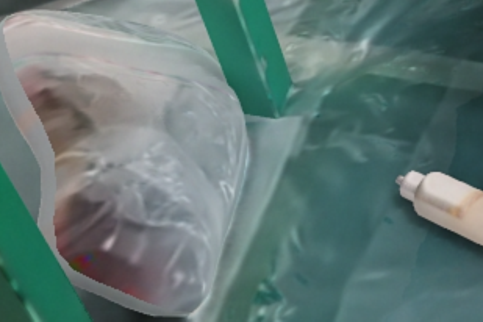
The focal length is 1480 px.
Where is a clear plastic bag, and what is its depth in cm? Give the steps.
Position in the image: (128, 153)
Edge pixels: (40, 180), (245, 123)
Span in pixels = √((245 − 40)² + (180 − 123)²) = 213 px
Actual span ≈ 18.0 cm
Depth = focal length × actual span ÷ span in pixels = 1480 × 18.0 ÷ 213 = 125.1 cm
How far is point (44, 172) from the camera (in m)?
1.196
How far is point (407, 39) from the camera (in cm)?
136.9
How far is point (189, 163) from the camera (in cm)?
122.1
